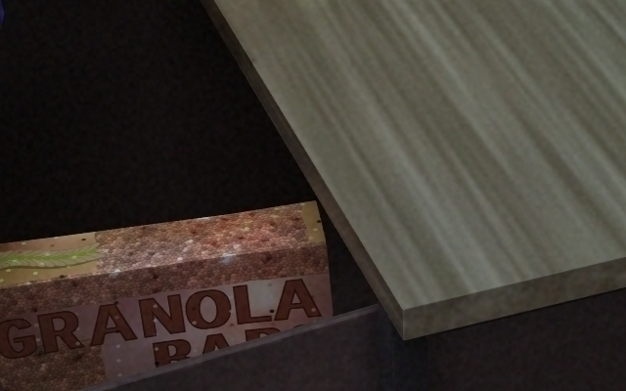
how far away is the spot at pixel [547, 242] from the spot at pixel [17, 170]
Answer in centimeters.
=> 40.6 centimeters.
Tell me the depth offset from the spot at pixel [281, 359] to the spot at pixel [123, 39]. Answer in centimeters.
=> 29.6 centimeters.
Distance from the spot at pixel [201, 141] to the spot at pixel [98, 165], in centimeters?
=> 5.9 centimeters.
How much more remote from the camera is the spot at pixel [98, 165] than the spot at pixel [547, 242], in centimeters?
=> 33.8 centimeters.
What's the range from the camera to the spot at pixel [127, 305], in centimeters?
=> 97.6 centimeters.
